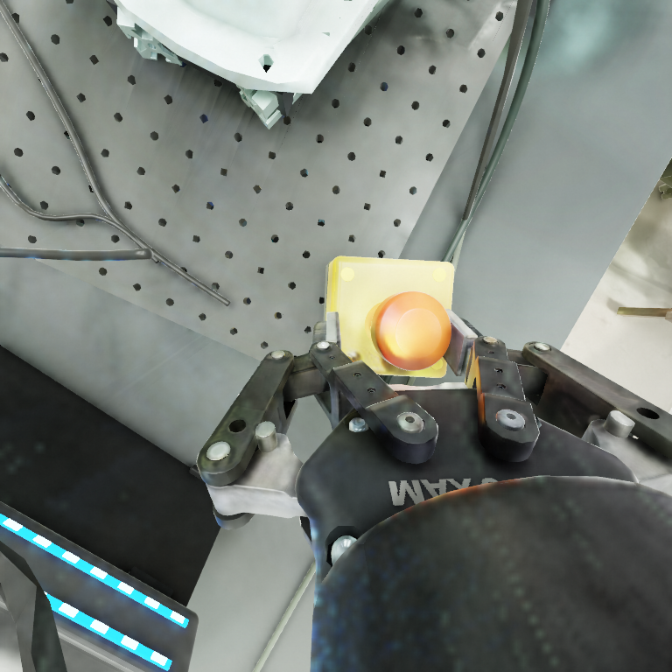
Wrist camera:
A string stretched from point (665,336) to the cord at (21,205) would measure seventy-one inches.
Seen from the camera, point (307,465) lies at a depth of three inches.
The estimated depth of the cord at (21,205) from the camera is eight inches.
